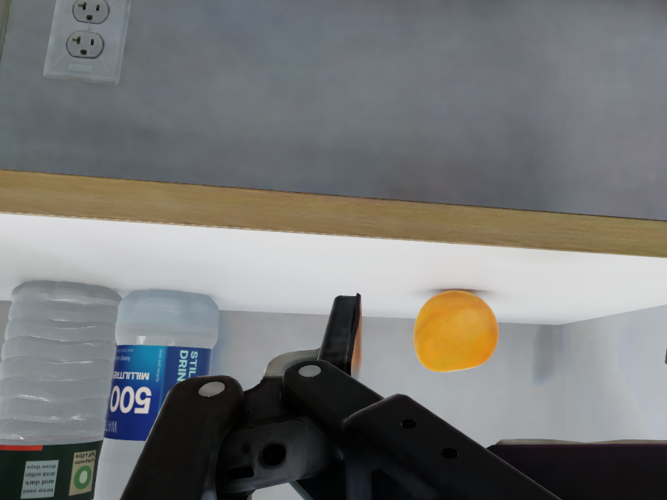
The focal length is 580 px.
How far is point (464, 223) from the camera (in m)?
0.250
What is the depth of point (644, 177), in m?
0.657
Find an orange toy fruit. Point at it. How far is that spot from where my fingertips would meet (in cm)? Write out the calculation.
Where the fingertips would meet: at (506, 306), depth ≈ 17.3 cm
Orange toy fruit: at (453, 321), depth ≈ 35.0 cm
Ahead = object depth - fingertip depth = 35.0 - 17.3 = 17.7 cm
Right of the fingertips ≈ 0.4 cm
Down from the fingertips ≈ 2.9 cm
Distance = √(ahead² + right² + down²) = √(17.7² + 0.4² + 2.9²) = 17.9 cm
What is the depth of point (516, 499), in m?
0.077
